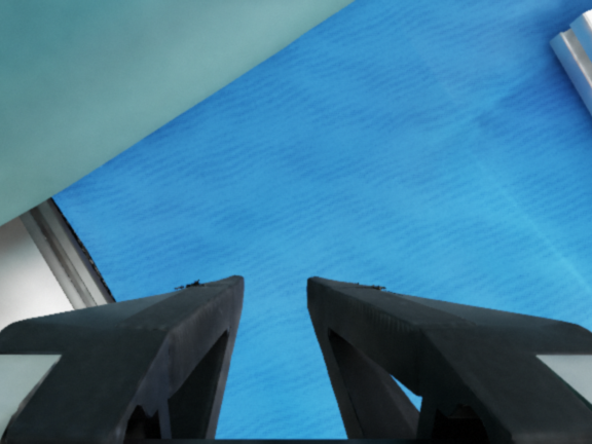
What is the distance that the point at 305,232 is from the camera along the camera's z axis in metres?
0.254

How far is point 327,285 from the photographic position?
0.367 feet

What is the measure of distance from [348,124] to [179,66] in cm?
11.2

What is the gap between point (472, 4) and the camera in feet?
0.907

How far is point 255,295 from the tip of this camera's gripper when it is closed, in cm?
12.1

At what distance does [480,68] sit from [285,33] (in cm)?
12.9

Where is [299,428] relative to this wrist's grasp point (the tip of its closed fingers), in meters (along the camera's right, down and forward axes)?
(0.008, 0.101, 0.110)

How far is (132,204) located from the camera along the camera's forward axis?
251 millimetres

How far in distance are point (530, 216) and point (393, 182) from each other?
3.38 inches

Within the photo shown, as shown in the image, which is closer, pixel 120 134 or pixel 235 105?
pixel 120 134

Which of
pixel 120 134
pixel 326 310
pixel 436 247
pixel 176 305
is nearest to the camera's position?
pixel 176 305

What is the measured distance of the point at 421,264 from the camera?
0.255 metres

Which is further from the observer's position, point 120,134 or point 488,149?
point 488,149

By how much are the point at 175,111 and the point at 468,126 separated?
0.187 meters

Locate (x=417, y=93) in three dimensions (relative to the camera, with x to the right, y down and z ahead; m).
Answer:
(0.078, -0.084, 0.268)

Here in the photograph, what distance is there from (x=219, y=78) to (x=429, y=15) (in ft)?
0.479

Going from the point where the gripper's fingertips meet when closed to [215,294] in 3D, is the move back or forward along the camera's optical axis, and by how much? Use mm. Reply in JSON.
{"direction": "back", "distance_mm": 40}

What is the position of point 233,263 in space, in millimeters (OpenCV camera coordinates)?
(-40, 26, 250)

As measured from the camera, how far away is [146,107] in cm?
23.2

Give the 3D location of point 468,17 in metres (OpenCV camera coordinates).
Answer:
(0.112, -0.135, 0.275)

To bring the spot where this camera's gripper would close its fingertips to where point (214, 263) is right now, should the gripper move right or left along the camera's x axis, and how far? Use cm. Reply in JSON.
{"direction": "left", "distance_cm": 4.6}

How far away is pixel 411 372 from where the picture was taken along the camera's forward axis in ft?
0.205

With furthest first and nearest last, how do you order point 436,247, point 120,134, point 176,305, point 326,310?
point 436,247 → point 120,134 → point 326,310 → point 176,305

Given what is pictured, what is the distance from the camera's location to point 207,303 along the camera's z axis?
80mm

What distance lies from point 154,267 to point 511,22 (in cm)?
28.2

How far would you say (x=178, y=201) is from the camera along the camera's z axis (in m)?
0.253
